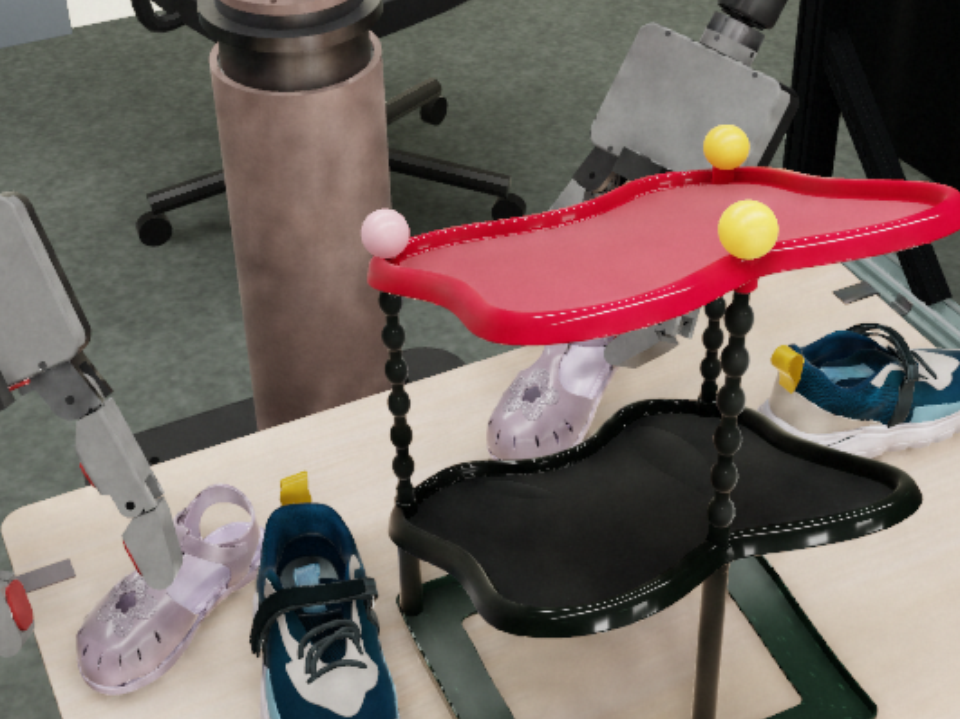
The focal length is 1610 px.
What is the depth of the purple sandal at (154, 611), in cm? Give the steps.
Actual size: about 17.5 cm
Opposite edges: (86, 684), (252, 507)
Apparent size = sqrt((252 - 86)^2 + (684 - 507)^2) = 243 px
Distance from the camera = focal length * actual size / apparent size = 1610 * 17.5 / 243 = 115.9 cm
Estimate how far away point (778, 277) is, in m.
1.545
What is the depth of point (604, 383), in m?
1.329
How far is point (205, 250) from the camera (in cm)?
266.7
